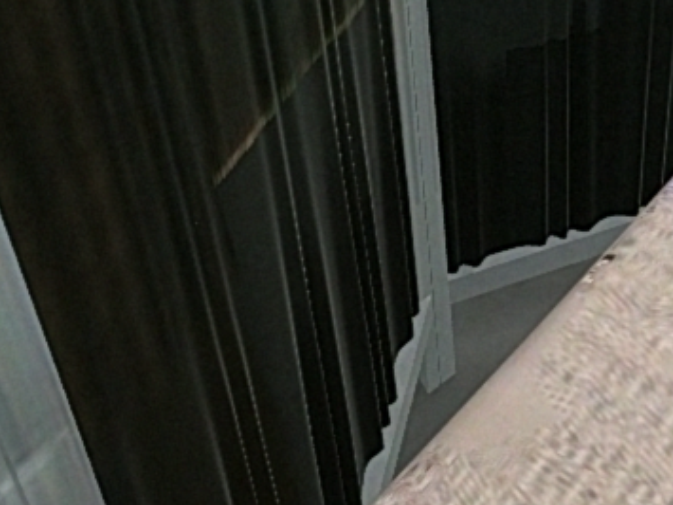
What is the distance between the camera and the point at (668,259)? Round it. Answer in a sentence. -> The point at (668,259) lies at roughly 36cm from the camera.
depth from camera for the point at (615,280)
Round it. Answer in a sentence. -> The point at (615,280) lies at roughly 35cm from the camera.
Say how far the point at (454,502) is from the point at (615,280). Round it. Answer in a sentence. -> The straight-line distance between the point at (454,502) and the point at (615,280) is 9cm.
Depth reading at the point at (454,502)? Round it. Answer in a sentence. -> The distance between the lens and the point at (454,502) is 30cm.
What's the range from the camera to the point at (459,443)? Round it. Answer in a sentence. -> The z-distance from the camera to the point at (459,443) is 32cm.
